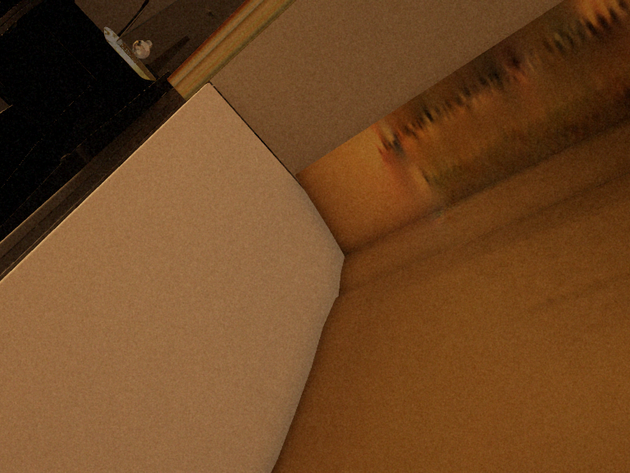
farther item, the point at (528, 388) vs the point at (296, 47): The point at (296, 47).
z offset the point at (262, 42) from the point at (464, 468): 8.3cm.
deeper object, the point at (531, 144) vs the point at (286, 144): The point at (286, 144).
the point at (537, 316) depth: 14.4cm.
